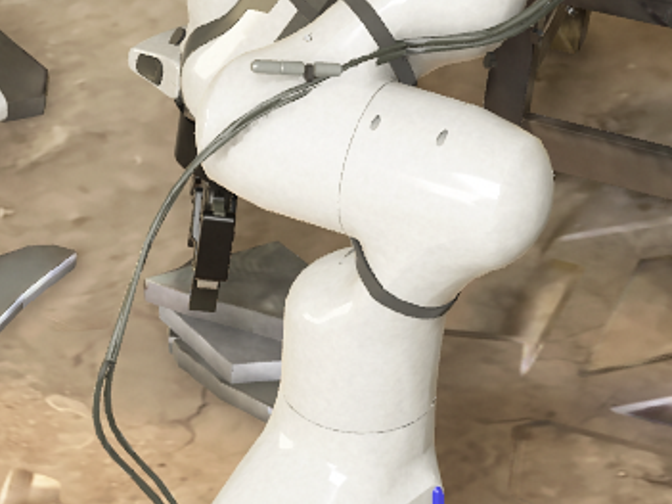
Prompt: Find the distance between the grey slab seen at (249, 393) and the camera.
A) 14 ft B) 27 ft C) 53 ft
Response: A

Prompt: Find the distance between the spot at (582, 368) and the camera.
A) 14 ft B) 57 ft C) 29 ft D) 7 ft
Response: A

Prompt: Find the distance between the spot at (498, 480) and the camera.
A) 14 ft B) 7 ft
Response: A

